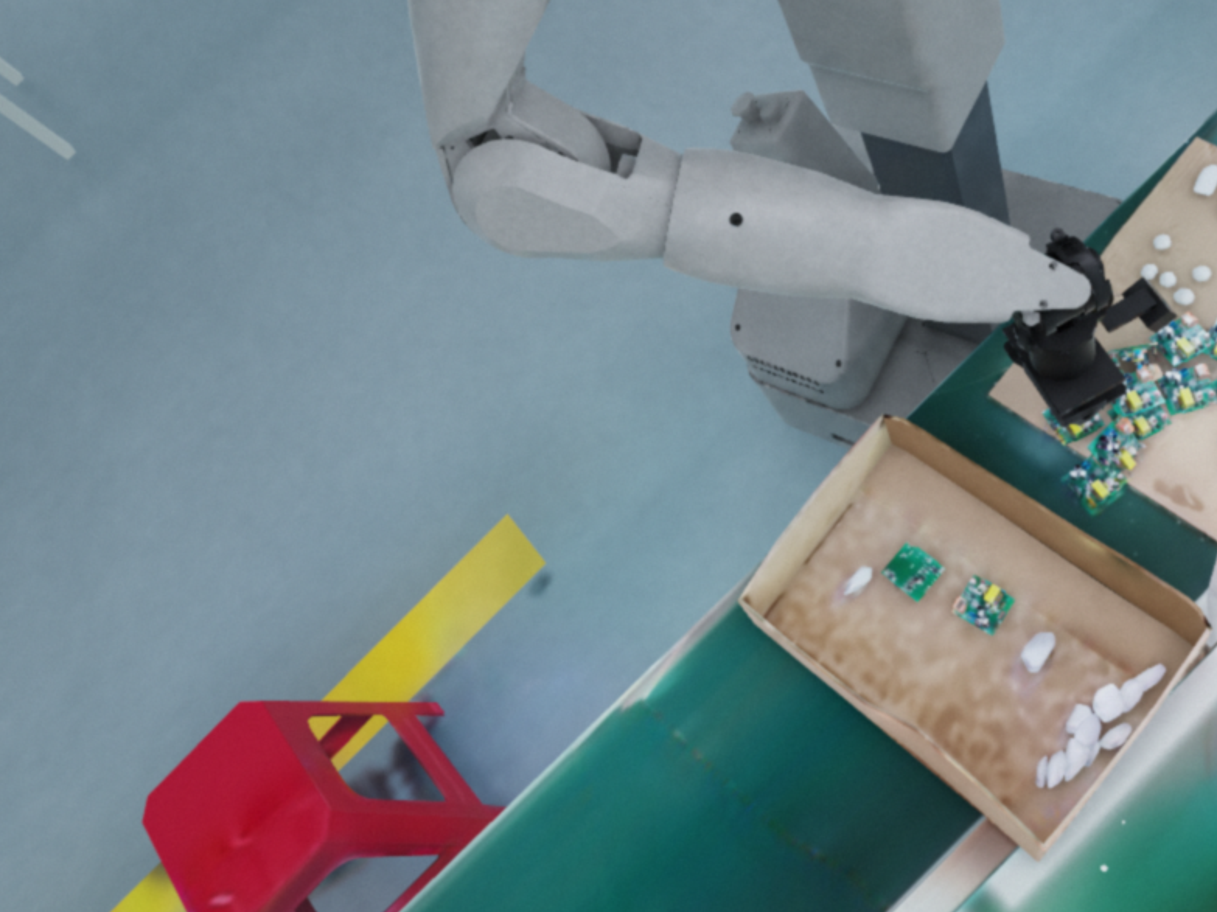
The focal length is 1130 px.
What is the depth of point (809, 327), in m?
1.709
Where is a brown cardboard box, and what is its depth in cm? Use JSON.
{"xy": [891, 482], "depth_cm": 120.3}
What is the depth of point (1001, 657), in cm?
110.1
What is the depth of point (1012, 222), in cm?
183.5
